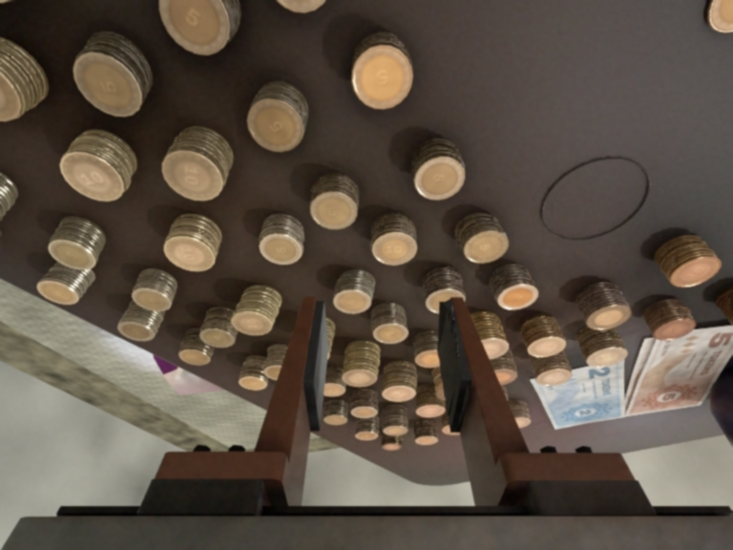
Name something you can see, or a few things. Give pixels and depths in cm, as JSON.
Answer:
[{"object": "stacked coin", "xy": [370, 77], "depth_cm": 15.8}, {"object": "brown note", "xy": [684, 372], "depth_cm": 35.4}]

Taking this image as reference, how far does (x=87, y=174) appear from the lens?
0.19 meters

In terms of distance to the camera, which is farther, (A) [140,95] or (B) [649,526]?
(A) [140,95]

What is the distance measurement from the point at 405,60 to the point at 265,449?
0.471 feet

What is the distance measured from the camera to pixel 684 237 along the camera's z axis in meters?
0.24

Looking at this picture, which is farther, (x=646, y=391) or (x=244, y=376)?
(x=646, y=391)

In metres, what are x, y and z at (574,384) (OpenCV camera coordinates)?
(0.198, 0.104, 0.375)

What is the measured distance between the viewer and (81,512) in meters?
0.08

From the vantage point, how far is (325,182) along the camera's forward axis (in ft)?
0.67

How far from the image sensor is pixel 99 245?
0.778 ft

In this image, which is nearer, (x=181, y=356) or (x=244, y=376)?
(x=181, y=356)

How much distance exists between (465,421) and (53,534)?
0.10 metres

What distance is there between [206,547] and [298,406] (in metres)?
0.04

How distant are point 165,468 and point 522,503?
77 mm

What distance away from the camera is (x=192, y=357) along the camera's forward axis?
0.31 meters

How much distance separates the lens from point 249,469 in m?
0.08

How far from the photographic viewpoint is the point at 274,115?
16.9 cm

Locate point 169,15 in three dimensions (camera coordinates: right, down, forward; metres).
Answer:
(-0.071, -0.094, 0.142)
